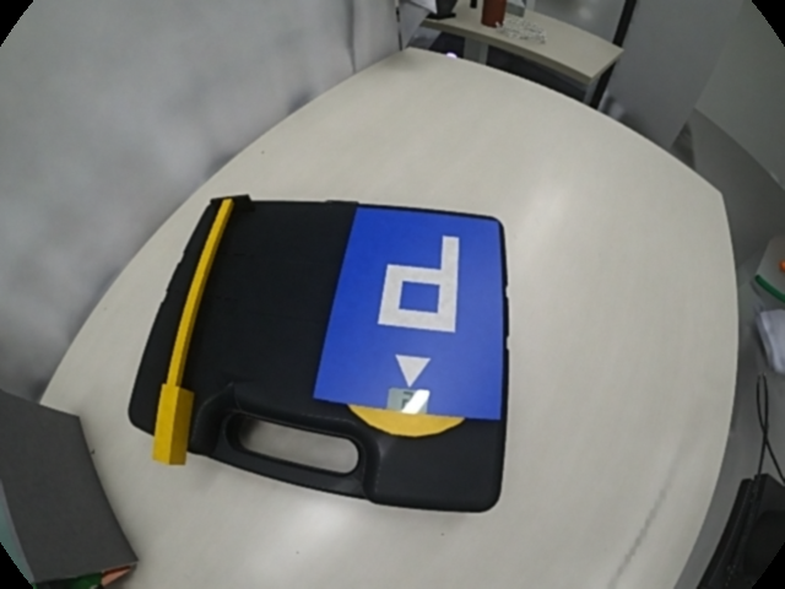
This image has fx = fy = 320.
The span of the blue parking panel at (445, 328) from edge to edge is 106 millimeters.
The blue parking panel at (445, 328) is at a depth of 188 millimeters.
